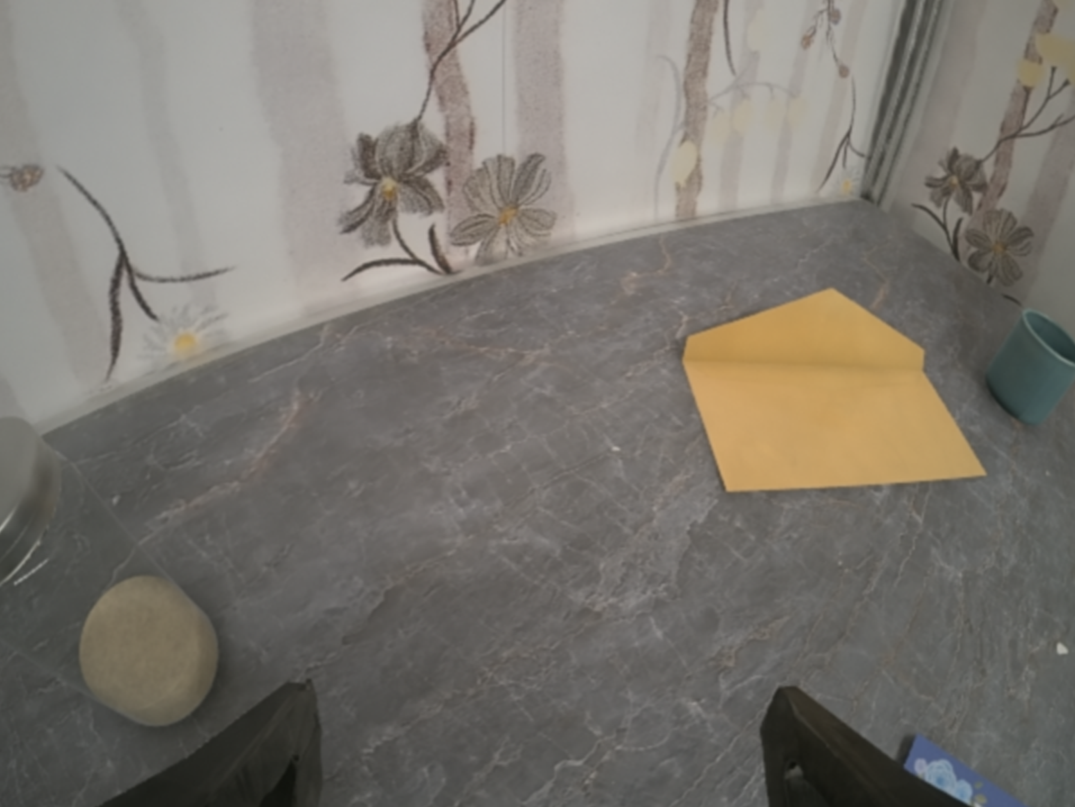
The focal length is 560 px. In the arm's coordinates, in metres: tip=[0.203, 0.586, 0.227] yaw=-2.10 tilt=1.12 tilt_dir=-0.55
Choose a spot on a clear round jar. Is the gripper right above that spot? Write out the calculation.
Clear round jar: pixel (107, 595)
Where the gripper would land: (524, 793)
Gap right in the image ≈ -0.141 m
Gap up in the image ≈ 0.033 m
Image right, in the arm's axes = (cos(yaw), sin(yaw)) = (cos(-2.10), sin(-2.10)) = (-0.505, -0.863)
Image up, in the arm's axes = (-sin(yaw), cos(yaw)) = (0.863, -0.505)
Move = gap right × image right + gap up × image up = -0.141 × (-0.505, -0.863) + 0.033 × (0.863, -0.505) = (0.100, 0.105) m
New position = tip + move = (0.203, 0.586) + (0.100, 0.105) = (0.303, 0.691) m
Distance to move = √(0.100² + 0.105²) = 0.145 m
Lined up (within 0.02 m)? 0.145 ≥ 0.02, so no
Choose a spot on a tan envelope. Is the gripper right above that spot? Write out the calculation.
Tan envelope: pixel (829, 424)
Where the gripper would land: (524, 793)
Gap right in the image ≈ 0.198 m
Gap up in the image ≈ 0.208 m
Image right, in the arm's axes = (cos(yaw), sin(yaw)) = (cos(-2.10), sin(-2.10)) = (-0.505, -0.863)
Image up, in the arm's axes = (-sin(yaw), cos(yaw)) = (0.863, -0.505)
Move = gap right × image right + gap up × image up = 0.198 × (-0.505, -0.863) + 0.208 × (0.863, -0.505) = (0.080, -0.276) m
New position = tip + move = (0.203, 0.586) + (0.080, -0.276) = (0.283, 0.310) m
Distance to move = √(0.080² + (-0.276)²) = 0.287 m
Lined up (within 0.02 m)? 0.287 ≥ 0.02, so no
